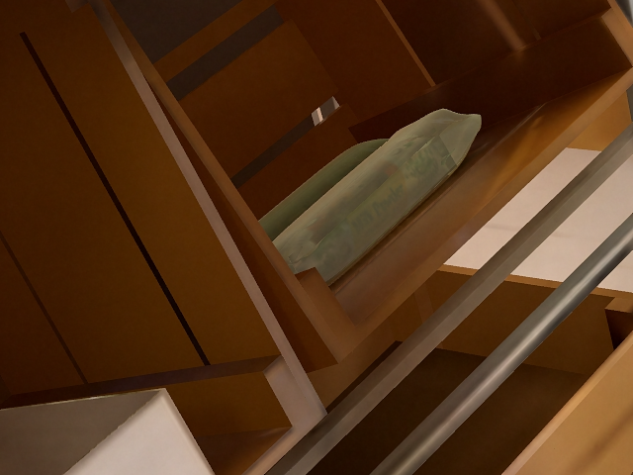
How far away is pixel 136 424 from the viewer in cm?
135.6

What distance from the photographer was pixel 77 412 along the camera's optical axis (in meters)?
1.46

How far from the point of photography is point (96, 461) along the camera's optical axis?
1.33 meters

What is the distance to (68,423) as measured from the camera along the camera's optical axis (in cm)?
147.4

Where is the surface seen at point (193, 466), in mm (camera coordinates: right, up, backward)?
(-84, -156, -1382)

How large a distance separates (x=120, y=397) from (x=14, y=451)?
0.17 meters

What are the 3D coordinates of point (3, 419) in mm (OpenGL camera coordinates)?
(-236, -137, -1531)

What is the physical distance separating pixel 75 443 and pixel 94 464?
0.515 ft

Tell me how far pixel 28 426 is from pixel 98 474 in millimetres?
197

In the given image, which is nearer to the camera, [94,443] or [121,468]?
[121,468]

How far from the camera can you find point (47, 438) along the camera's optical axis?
1.50 m

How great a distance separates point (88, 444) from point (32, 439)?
67 mm

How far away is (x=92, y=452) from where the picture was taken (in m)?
1.33

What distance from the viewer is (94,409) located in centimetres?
144.2

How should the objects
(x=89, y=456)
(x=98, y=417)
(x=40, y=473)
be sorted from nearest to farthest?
(x=89, y=456) → (x=98, y=417) → (x=40, y=473)

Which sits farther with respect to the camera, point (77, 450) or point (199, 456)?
point (77, 450)

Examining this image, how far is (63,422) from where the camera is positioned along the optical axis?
1.48m

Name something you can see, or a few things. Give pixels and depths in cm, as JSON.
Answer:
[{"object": "green package", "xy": [388, 180], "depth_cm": 171.4}]
